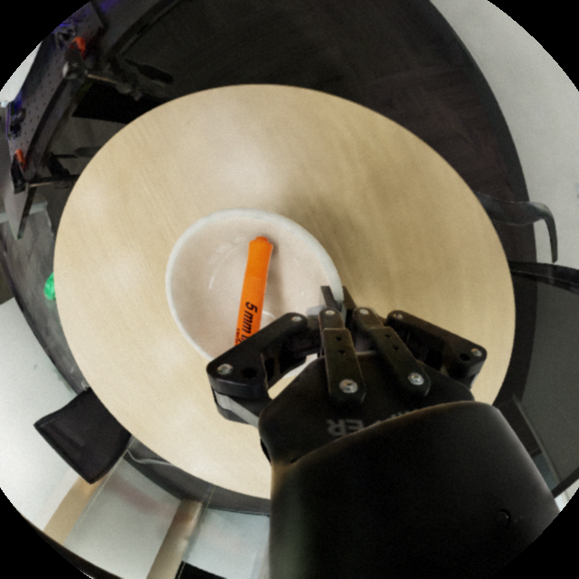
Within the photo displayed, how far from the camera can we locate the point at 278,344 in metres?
0.106

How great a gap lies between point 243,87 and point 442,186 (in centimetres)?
22.3

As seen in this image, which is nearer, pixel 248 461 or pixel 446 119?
pixel 248 461

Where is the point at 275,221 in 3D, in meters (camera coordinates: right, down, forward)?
(-0.008, -0.039, 0.133)

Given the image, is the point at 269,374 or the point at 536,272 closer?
the point at 269,374

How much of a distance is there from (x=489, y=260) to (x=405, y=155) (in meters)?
0.151

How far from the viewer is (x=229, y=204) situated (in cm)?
23.3

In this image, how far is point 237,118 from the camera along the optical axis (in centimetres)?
19.6

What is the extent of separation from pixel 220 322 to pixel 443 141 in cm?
104.7

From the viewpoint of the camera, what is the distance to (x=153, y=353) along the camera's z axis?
0.341m

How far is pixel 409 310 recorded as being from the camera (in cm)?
24.6

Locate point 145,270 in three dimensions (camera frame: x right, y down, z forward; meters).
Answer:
(-0.192, -0.026, 0.282)

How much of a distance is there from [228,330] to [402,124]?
0.979 m

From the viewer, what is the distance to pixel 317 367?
0.296 ft

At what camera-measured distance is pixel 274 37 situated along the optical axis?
0.622m

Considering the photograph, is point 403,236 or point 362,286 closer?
point 403,236

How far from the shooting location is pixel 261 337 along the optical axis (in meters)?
0.105
